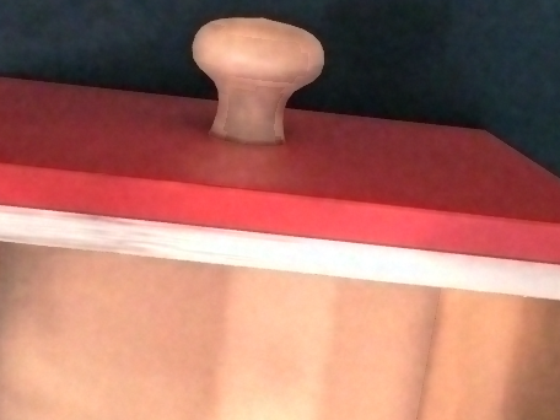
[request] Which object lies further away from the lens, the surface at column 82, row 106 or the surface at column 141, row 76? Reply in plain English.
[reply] Between the surface at column 82, row 106 and the surface at column 141, row 76, the one lying at greater depth is the surface at column 141, row 76.
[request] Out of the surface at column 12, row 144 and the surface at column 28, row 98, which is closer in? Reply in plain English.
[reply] Depth-wise, of the surface at column 12, row 144 and the surface at column 28, row 98, the nearer is the surface at column 12, row 144.
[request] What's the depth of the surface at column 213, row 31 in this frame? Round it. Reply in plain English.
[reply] The surface at column 213, row 31 sits 17 centimetres from the camera.
